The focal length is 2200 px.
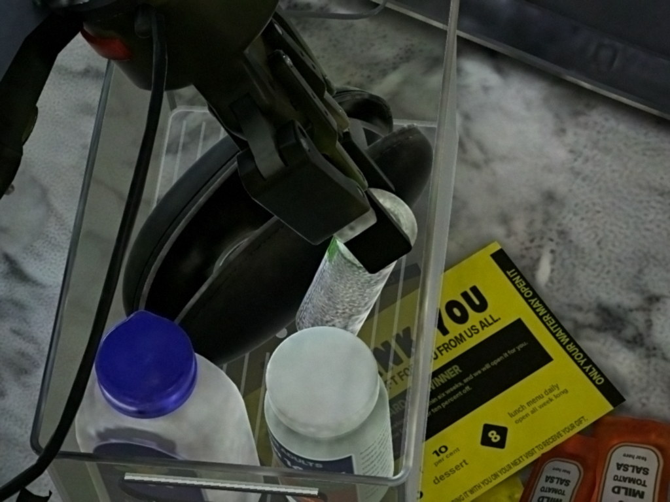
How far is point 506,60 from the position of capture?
1.103 m

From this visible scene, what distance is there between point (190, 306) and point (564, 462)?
0.182 m

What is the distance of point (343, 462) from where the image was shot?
3.027 ft

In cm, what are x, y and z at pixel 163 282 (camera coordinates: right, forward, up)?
(-8.0, 103.0, -1.5)

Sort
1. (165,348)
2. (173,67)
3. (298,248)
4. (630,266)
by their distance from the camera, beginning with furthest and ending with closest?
(630,266)
(298,248)
(165,348)
(173,67)

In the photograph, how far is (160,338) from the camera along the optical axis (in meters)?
0.872

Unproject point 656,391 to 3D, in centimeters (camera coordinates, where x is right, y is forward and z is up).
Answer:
(14.8, 101.0, -6.5)

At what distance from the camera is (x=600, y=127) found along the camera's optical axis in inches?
42.58

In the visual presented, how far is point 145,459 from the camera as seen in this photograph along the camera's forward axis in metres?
0.864

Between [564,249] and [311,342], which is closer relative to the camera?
[311,342]

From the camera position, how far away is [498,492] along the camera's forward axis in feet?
3.237

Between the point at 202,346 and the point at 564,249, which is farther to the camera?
the point at 564,249

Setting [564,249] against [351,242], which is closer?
[351,242]

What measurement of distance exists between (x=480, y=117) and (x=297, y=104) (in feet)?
0.834

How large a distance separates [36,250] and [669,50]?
0.324 metres

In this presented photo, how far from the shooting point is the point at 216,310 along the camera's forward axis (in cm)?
97.1

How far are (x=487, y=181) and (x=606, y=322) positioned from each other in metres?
0.095

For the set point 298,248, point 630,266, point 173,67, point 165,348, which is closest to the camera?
point 173,67

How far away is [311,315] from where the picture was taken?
953 millimetres

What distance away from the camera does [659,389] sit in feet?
3.315

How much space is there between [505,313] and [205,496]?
7.39 inches

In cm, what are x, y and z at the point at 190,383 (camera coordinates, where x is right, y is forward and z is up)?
(-5.7, 87.2, -5.3)

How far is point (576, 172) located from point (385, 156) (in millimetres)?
116
